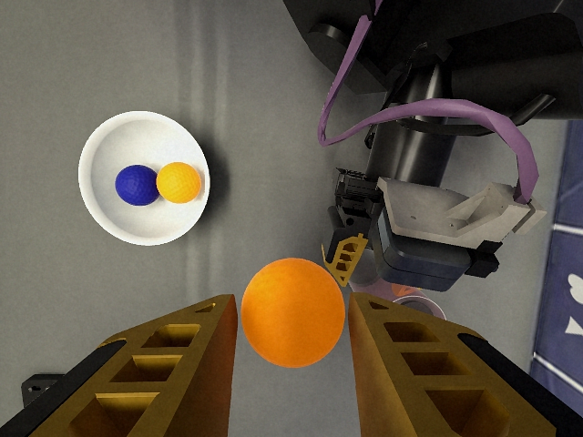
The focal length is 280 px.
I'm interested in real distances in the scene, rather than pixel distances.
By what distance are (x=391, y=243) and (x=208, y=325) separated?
0.101 metres

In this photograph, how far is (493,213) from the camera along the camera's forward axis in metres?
0.129

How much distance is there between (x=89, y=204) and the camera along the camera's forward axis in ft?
0.783

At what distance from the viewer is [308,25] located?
0.165 metres

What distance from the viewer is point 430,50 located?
5.62 inches

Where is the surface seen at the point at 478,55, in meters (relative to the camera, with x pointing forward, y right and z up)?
(0.135, 0.091, 0.079)

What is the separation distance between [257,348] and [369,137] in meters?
0.196

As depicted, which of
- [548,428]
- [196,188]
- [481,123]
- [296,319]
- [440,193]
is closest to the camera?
[548,428]

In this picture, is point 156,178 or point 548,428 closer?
point 548,428

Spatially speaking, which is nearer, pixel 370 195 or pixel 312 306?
pixel 312 306

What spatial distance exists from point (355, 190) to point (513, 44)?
0.108 m

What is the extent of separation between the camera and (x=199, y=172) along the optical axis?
0.273 meters

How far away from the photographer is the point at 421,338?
7.2cm

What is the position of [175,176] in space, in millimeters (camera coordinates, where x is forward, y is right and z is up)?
(240, -101, 37)

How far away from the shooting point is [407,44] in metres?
0.162

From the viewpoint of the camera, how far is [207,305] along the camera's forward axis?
83 mm

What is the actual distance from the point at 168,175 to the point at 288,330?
0.200 metres
